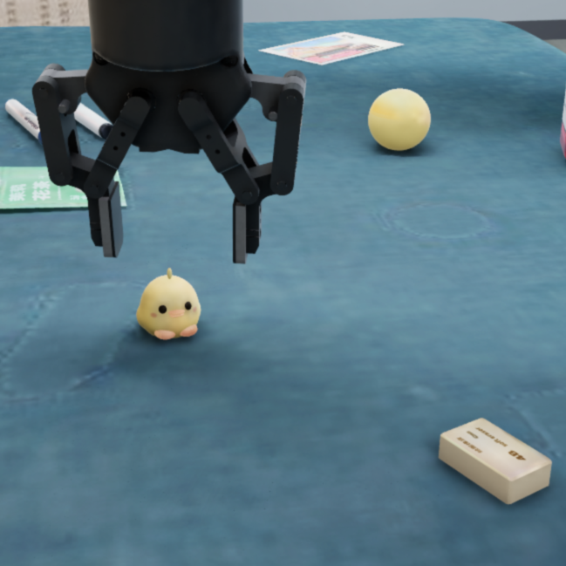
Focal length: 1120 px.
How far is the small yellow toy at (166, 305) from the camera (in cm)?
60.9
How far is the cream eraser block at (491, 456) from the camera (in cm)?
48.1
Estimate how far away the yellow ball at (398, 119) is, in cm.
92.1
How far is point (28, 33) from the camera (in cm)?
135.7
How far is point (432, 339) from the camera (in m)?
0.623
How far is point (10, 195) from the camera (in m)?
0.825
